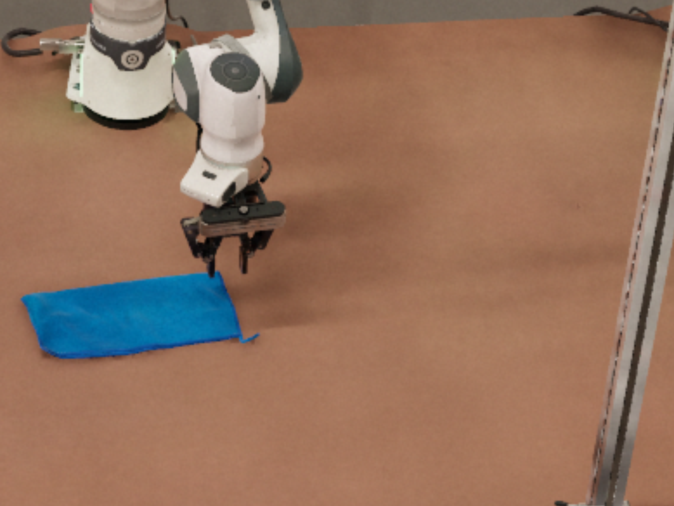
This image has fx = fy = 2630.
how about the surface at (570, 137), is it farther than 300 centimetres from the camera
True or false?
True.
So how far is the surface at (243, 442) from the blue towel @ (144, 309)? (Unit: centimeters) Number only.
31
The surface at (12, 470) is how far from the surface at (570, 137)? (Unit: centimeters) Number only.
115
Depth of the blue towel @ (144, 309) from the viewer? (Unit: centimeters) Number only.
382
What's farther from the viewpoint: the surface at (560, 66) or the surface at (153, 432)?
surface at (560, 66)
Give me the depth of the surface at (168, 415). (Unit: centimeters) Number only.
365
